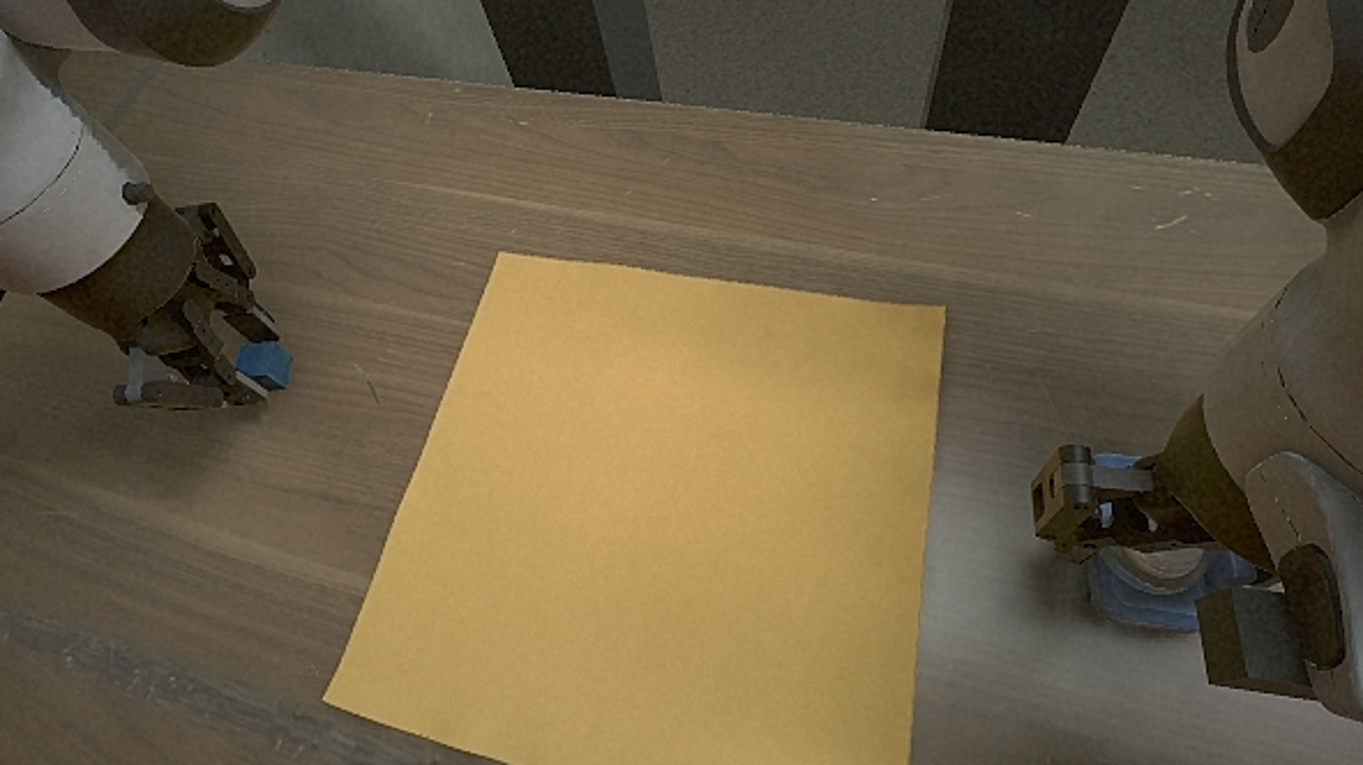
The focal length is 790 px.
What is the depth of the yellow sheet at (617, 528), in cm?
45.3
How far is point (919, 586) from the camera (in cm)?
41.2
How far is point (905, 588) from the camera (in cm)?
41.2
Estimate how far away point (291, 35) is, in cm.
122.8
